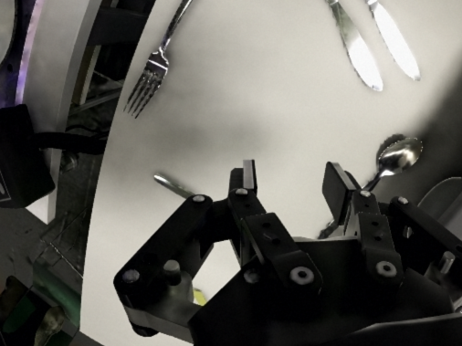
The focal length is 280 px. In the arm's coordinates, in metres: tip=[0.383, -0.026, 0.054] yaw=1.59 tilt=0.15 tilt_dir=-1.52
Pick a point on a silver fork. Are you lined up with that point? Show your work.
Silver fork: at (158, 61)
Where the gripper would land: (288, 122)
Gap right in the picture ≈ -0.137 m
Gap up in the picture ≈ 0.061 m
Picture right, in the arm's axes = (cos(yaw), sin(yaw)) = (cos(1.59), sin(1.59)) = (-0.019, 1.000)
Picture up, in the arm's axes = (-sin(yaw), cos(yaw)) = (-1.000, -0.019)
Move = gap right * picture right + gap up * picture up = -0.137 * (-0.019, 1.000) + 0.061 * (-1.000, -0.019) = (-0.058, -0.138) m
New position = tip + move = (0.383, -0.026) + (-0.058, -0.138) = (0.325, -0.164) m
Distance to move = sqrt((-0.058)^2 + (-0.138)^2) = 0.150 m
Lined up (within 0.02 m)? 0.150 >= 0.02, so no
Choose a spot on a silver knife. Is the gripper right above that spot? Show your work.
Silver knife: at (404, 56)
Where the gripper would land: (288, 122)
Gap right in the picture ≈ 0.116 m
Gap up in the picture ≈ 0.083 m
Picture right, in the arm's axes = (cos(yaw), sin(yaw)) = (cos(1.59), sin(1.59)) = (-0.019, 1.000)
Picture up, in the arm's axes = (-sin(yaw), cos(yaw)) = (-1.000, -0.019)
Move = gap right * picture right + gap up * picture up = 0.116 * (-0.019, 1.000) + 0.083 * (-1.000, -0.019) = (-0.085, 0.114) m
New position = tip + move = (0.383, -0.026) + (-0.085, 0.114) = (0.298, 0.088) m
Distance to move = sqrt((-0.085)^2 + 0.114^2) = 0.142 m
Lined up (within 0.02 m)? 0.142 >= 0.02, so no
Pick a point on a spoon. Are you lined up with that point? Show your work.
Spoon: at (389, 165)
Where the gripper would land: (288, 122)
Gap right in the picture ≈ 0.119 m
Gap up in the picture ≈ -0.037 m
Picture right, in the arm's axes = (cos(yaw), sin(yaw)) = (cos(1.59), sin(1.59)) = (-0.019, 1.000)
Picture up, in the arm's axes = (-sin(yaw), cos(yaw)) = (-1.000, -0.019)
Move = gap right * picture right + gap up * picture up = 0.119 * (-0.019, 1.000) + (-0.037) * (-1.000, -0.019) = (0.035, 0.120) m
New position = tip + move = (0.383, -0.026) + (0.035, 0.120) = (0.418, 0.094) m
Distance to move = sqrt(0.035^2 + 0.120^2) = 0.125 m
Lined up (within 0.02 m)? 0.125 >= 0.02, so no
